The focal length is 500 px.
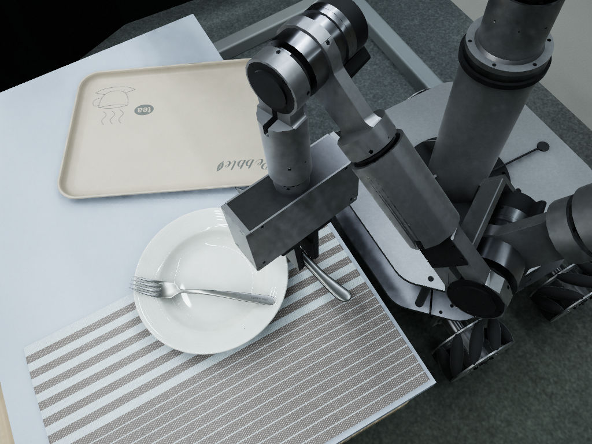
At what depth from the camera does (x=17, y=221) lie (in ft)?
2.543

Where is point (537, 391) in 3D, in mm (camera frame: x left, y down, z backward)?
(-598, 419, -1231)

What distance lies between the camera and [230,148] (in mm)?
810

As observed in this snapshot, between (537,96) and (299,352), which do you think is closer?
(299,352)

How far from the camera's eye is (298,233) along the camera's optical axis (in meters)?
0.534

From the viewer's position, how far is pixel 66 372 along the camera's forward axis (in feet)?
2.155

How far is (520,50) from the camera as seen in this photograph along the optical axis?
2.446 feet

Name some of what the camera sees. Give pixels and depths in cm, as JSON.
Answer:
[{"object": "silver steak knife", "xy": [335, 289], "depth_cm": 61.1}, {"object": "silver fork", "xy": [170, 289], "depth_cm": 66.9}]

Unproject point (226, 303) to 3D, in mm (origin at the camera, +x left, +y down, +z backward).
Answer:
(94, 111, -675)

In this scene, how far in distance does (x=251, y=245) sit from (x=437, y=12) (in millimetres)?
1718

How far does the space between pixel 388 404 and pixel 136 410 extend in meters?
0.316

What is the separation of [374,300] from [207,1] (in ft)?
5.620

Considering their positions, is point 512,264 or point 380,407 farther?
point 380,407

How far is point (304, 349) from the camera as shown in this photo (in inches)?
25.63

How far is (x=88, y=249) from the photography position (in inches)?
29.29

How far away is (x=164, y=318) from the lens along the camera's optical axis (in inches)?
25.62

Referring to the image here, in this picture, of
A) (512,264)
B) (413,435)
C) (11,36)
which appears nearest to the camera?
(512,264)

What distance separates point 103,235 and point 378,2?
1583 mm
